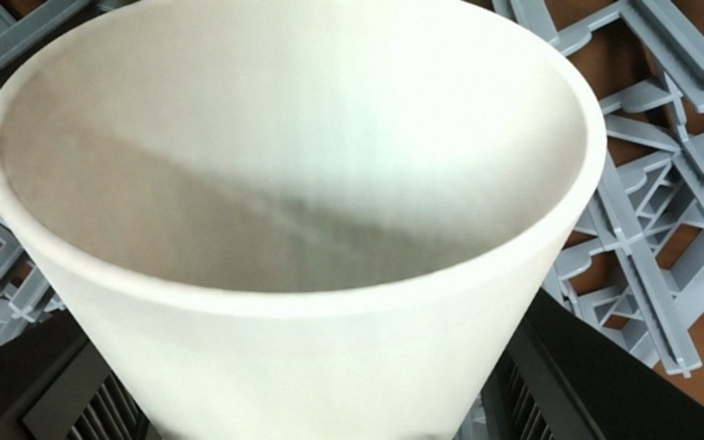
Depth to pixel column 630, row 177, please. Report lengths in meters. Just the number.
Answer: 0.257
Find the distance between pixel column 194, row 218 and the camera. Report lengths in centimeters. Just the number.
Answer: 11.5
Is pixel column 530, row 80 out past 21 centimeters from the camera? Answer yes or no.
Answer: No.
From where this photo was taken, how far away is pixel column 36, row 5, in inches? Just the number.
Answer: 10.0
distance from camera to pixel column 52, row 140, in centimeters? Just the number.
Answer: 7.8
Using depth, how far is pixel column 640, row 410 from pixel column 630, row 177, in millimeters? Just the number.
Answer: 211
